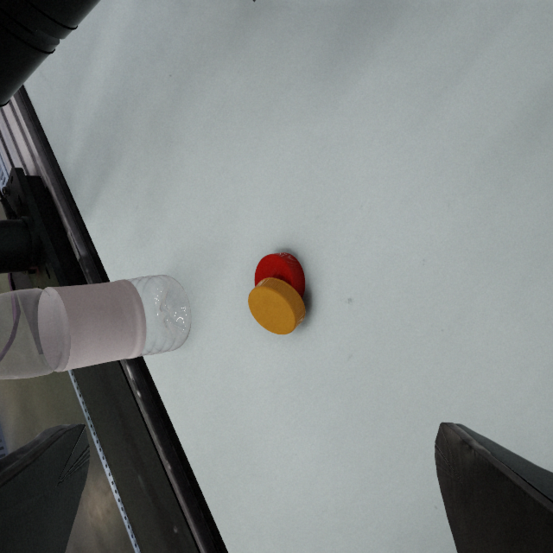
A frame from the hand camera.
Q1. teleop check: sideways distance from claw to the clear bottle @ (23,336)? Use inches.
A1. 6.5 to the left

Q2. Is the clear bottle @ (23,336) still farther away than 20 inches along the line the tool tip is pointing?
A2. no

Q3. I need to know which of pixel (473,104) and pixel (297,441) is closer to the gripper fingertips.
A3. pixel (473,104)

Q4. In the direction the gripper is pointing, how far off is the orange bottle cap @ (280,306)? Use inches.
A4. 7.5

